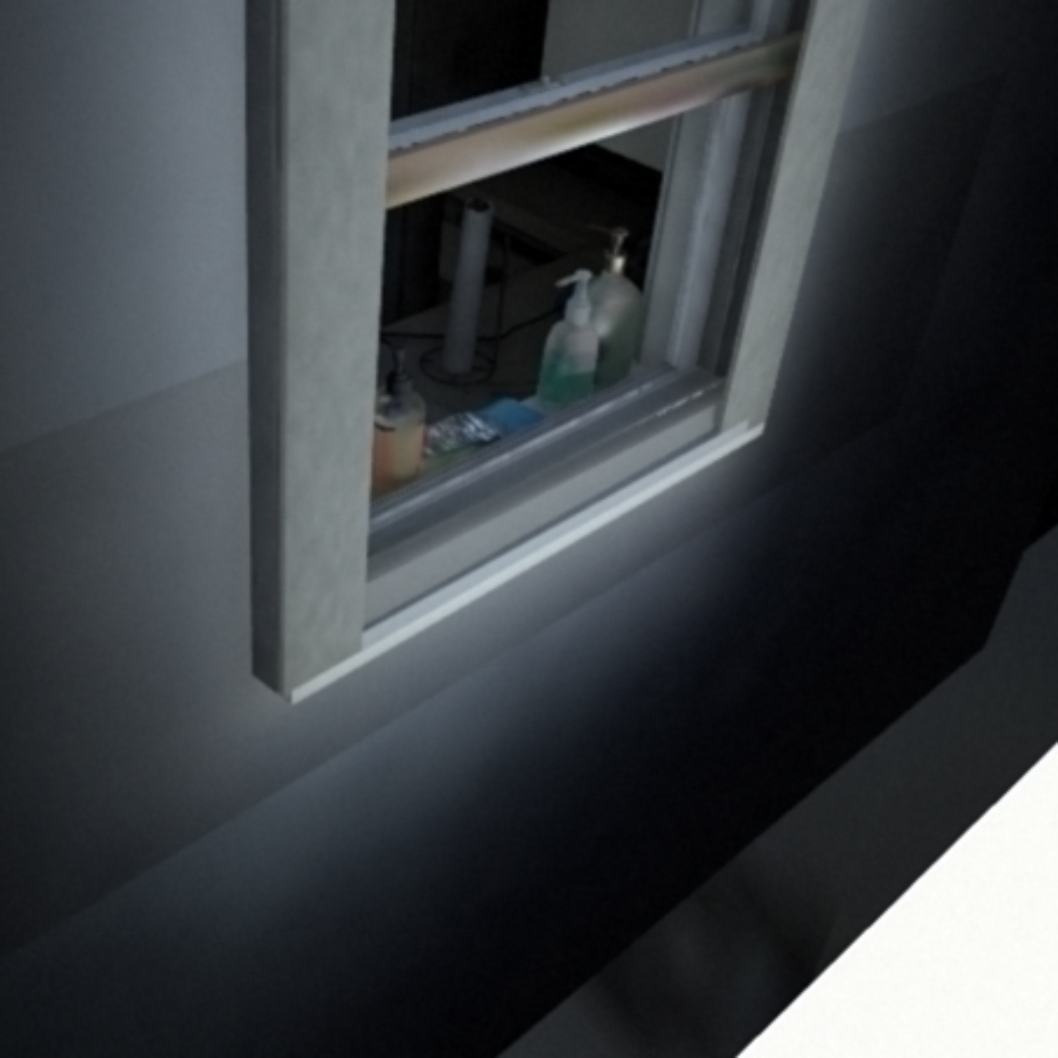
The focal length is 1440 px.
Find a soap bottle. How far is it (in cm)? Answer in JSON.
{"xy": [566, 360], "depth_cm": 177.6}
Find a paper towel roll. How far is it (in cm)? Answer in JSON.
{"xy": [456, 353], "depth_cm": 235.7}
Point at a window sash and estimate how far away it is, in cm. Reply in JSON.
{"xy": [699, 281], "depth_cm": 173.2}
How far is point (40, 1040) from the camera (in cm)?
145.4
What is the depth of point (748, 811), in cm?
274.1
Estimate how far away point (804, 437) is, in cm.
205.2
